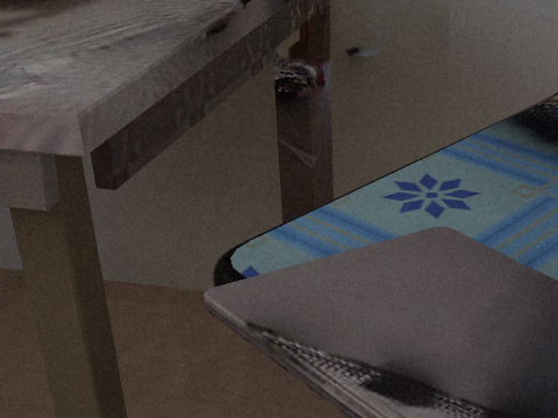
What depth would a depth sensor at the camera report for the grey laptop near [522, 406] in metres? approximately 0.577 m
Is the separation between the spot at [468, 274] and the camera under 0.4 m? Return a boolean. false
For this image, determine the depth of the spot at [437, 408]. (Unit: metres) approximately 0.580 m
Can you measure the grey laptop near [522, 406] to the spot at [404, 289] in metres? approximately 0.146 m
